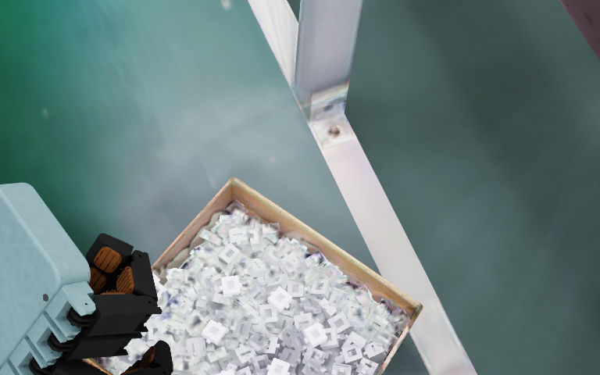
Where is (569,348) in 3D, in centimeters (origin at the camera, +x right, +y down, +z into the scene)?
(24.8, 14.8, 90.9)

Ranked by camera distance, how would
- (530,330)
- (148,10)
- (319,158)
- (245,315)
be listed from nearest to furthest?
1. (245,315)
2. (530,330)
3. (319,158)
4. (148,10)

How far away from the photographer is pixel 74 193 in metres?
0.948

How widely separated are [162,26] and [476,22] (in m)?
0.342

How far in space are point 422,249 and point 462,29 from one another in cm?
27.4

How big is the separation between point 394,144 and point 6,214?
1.553 ft

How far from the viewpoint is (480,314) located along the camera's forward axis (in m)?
0.920

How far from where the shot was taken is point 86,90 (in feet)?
3.296

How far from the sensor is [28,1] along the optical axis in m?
1.055

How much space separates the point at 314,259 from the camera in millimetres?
859

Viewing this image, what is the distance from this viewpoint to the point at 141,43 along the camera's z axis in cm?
103.6

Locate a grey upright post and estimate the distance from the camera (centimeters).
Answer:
(331, 73), 92.8 centimeters

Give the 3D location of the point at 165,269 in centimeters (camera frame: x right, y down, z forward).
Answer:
(-11.7, 7.1, 85.5)

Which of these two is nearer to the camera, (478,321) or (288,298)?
(288,298)

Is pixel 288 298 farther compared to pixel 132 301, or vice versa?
pixel 288 298

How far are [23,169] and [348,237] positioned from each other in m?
0.322

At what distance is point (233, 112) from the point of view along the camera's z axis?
100.2 centimetres

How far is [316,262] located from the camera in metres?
0.860
